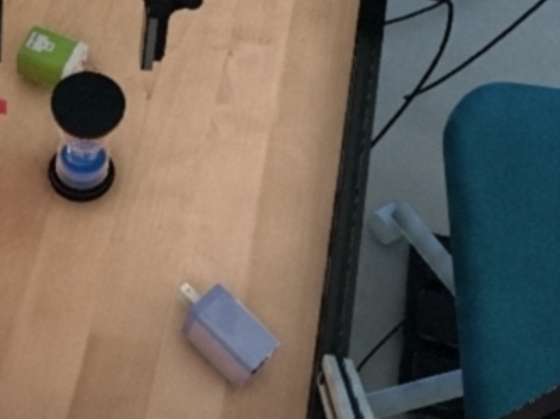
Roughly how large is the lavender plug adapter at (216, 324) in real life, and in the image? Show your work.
True span ~ 7.4 cm
Edges: (180, 288), (259, 367)
Apparent span = sqrt((259 - 180)**2 + (367 - 288)**2) = 112 px
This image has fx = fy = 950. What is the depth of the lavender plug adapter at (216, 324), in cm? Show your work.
Depth = focal length * true span / apparent span = 950 * 7.4 / 112 = 62.8 cm
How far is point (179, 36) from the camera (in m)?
0.755
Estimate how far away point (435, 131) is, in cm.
170.1
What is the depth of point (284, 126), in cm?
73.8
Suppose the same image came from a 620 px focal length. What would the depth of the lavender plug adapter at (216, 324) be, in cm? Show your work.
Depth = focal length * true span / apparent span = 620 * 7.4 / 112 = 41.0 cm
